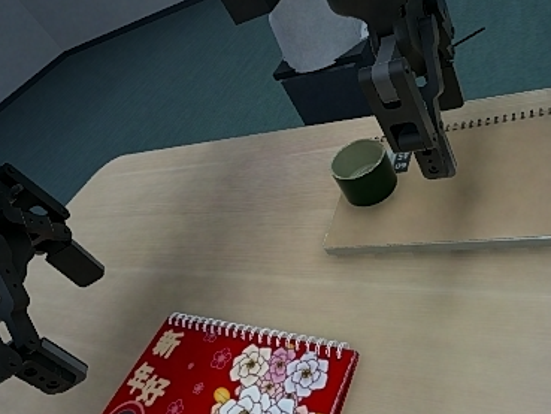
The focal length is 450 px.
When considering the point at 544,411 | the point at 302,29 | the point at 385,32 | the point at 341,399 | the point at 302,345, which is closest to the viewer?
the point at 385,32

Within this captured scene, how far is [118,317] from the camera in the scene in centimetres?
52.2

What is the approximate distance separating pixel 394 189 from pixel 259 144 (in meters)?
0.27

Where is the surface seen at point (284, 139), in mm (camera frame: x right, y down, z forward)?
(15, -95, 611)

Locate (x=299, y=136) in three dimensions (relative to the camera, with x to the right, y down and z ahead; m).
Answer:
(0.035, -0.097, 0.597)

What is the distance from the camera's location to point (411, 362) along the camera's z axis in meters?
0.32

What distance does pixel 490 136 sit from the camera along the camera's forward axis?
402mm

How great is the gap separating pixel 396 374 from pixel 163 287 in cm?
29.2

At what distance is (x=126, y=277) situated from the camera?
57.0cm

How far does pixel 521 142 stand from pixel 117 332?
0.45m

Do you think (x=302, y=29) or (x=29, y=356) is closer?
(x=29, y=356)

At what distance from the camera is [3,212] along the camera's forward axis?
0.28m

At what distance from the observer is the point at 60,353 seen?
0.906 feet

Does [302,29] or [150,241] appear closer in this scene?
[150,241]

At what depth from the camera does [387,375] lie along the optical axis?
31.8cm

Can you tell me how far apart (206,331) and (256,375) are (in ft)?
0.27

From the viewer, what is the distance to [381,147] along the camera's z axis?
41.1cm

